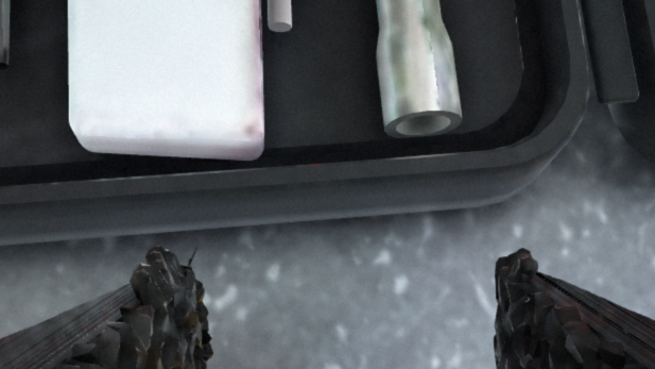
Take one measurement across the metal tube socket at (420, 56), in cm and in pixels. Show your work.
Actual size: about 1.5 cm
Edge pixels: (376, 62), (453, 53)
Apparent size = sqrt((453 - 376)^2 + (62 - 53)^2) = 78 px
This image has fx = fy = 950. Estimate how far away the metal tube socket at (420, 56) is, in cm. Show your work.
Distance = focal length * actual size / apparent size = 950 * 1.5 / 78 = 18.3 cm
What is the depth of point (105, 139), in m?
0.175
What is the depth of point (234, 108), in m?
0.174
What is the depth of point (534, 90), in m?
0.196
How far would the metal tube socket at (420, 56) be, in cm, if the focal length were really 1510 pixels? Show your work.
Distance = focal length * actual size / apparent size = 1510 * 1.5 / 78 = 29.0 cm
